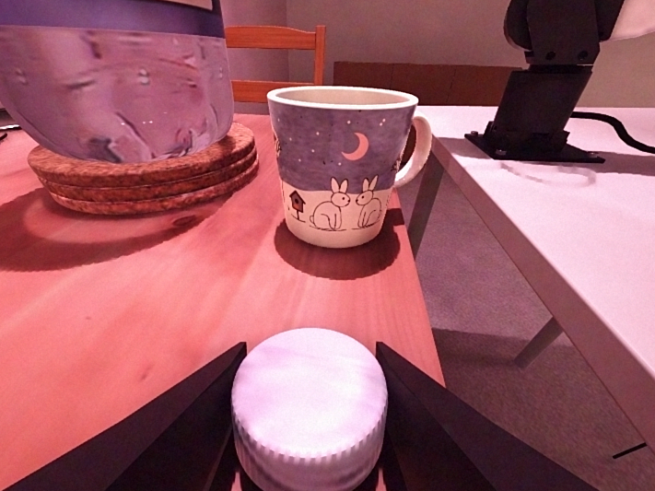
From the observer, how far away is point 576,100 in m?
0.231

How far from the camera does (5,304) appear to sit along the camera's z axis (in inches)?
4.53

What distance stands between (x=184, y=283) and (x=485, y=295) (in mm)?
1292

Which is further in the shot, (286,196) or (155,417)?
(286,196)

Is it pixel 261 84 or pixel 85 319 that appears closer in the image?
pixel 85 319

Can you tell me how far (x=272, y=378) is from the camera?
0.069 meters

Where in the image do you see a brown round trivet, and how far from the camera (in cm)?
(194, 200), 19.3 cm

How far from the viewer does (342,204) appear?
13.7cm

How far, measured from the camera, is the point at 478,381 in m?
0.847

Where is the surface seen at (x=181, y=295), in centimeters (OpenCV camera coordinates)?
(-7.4, 2.5, 12.5)

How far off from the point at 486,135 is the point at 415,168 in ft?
0.566

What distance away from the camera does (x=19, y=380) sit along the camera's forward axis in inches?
3.54

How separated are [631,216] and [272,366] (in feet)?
0.756

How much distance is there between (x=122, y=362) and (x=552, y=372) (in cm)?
120.5

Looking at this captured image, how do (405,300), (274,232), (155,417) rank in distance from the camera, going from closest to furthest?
(155,417) < (405,300) < (274,232)

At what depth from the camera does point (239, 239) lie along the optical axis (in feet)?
0.539

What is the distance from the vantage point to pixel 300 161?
4.98 inches

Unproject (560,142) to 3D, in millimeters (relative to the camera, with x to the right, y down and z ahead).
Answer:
(224, -101, 250)

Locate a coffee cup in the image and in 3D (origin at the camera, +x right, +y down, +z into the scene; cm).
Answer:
[353, 177], at (1.2, -3.5, 12.7)
